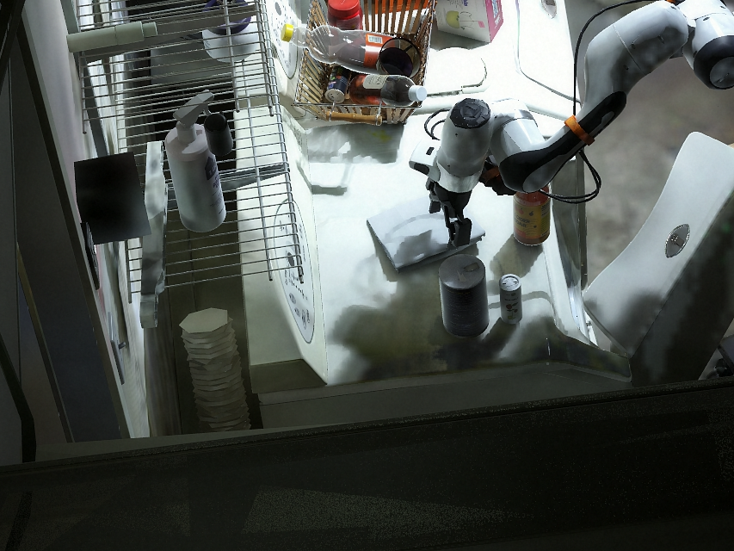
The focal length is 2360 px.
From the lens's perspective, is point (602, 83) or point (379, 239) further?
point (379, 239)

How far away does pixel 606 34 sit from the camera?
4.146m

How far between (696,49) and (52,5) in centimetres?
115.3

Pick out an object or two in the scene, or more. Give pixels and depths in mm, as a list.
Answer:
- clear bottle (347, 55): 4689 mm
- white pump bottle (189, 164): 3973 mm
- dryer door (670, 257): 4472 mm
- translucent plastic strip (159, 204): 4122 mm

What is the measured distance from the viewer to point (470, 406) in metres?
4.324

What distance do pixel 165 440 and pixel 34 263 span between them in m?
0.997

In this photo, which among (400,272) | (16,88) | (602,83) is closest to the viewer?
(16,88)

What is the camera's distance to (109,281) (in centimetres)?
396.9

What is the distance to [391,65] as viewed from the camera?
4.708m

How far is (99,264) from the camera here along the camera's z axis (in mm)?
3819

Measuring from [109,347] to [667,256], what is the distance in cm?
126.5

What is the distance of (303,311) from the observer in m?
4.289

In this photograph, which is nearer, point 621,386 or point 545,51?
point 621,386

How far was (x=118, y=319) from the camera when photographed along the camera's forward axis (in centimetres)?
402.2

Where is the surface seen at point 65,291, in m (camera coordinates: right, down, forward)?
(-0.450, 0.024, 3.519)

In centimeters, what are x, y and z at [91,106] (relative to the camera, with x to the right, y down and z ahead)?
(-47.1, -28.9, 403.4)

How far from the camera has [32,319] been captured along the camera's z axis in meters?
3.532

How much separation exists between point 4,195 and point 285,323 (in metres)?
1.504
